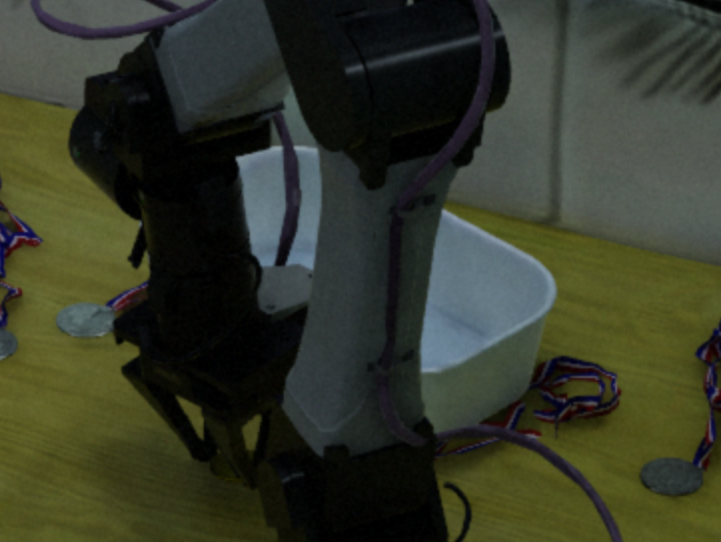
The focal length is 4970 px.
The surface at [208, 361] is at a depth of 2.76 m.
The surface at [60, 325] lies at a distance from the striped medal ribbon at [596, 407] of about 0.33 m.
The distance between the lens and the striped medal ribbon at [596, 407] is 2.93 m.
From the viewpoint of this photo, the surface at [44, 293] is 3.02 m away.
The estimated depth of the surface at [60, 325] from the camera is 2.99 m.
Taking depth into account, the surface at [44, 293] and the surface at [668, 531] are 0.43 m apart.
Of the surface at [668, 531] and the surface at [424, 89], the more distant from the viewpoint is the surface at [668, 531].
